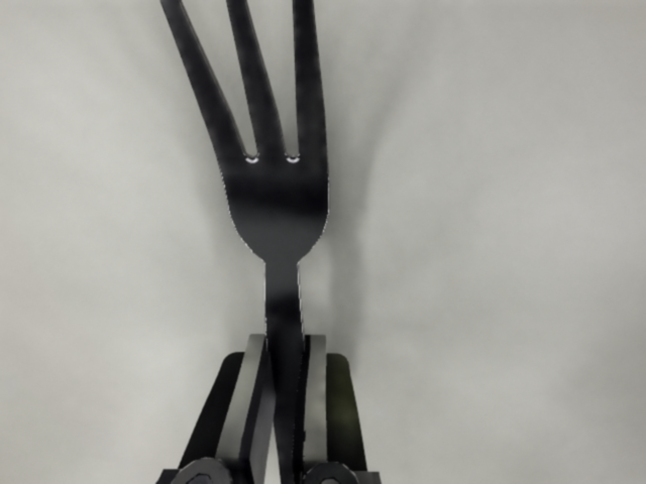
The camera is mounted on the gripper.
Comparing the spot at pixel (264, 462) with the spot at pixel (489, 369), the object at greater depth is the spot at pixel (489, 369).
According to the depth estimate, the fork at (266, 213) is 8 centimetres from the camera.
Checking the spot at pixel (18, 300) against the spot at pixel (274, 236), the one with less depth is the spot at pixel (274, 236).
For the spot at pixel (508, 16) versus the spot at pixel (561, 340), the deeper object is the spot at pixel (561, 340).
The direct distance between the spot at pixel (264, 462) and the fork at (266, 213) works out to 6 centimetres.
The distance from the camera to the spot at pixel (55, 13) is 7 centimetres.
